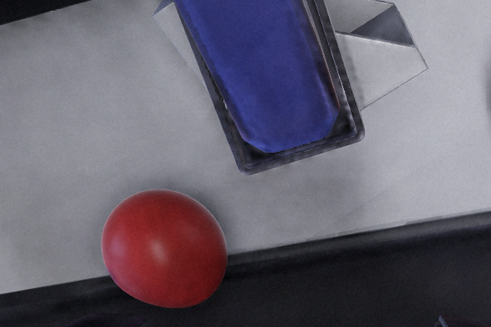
Edge to edge, the red toy apple at column 168, row 240 spans 3.1 cm.
The camera's distance to the red toy apple at column 168, row 240 comes out to 20.7 cm.
